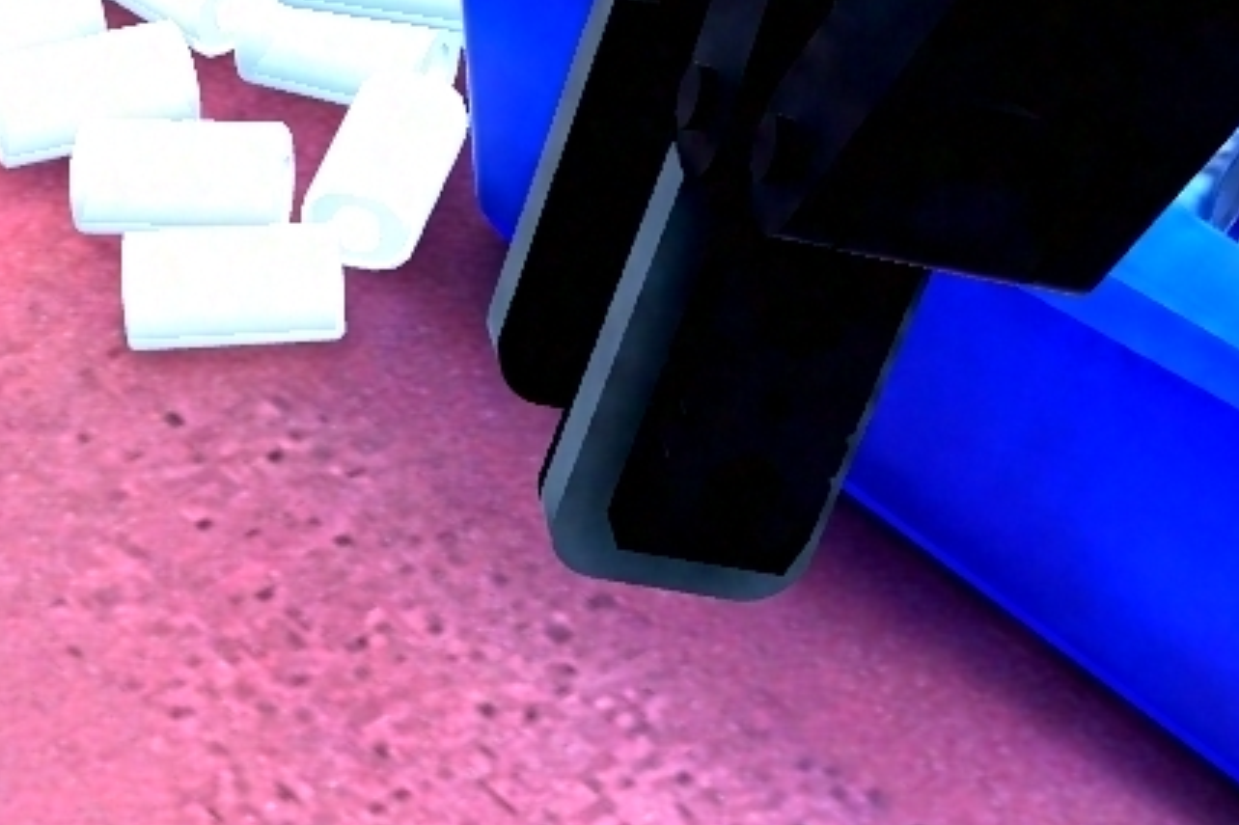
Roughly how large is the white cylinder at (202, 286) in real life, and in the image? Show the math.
Real size ≈ 2.5 cm
Edges: (122, 291), (343, 279)
Apparent size = sqrt((343 - 122)^2 + (291 - 279)^2) = 221 px
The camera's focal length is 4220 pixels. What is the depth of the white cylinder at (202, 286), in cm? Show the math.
Distance from the camera = focal length * real size / apparent size = 4220 * 2.5 / 221 = 47.7 cm
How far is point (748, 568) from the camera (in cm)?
33.3
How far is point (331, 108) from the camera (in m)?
0.52
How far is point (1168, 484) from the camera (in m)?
0.41
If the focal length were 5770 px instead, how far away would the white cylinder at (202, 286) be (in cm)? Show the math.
Distance from the camera = focal length * real size / apparent size = 5770 * 2.5 / 221 = 65.3 cm
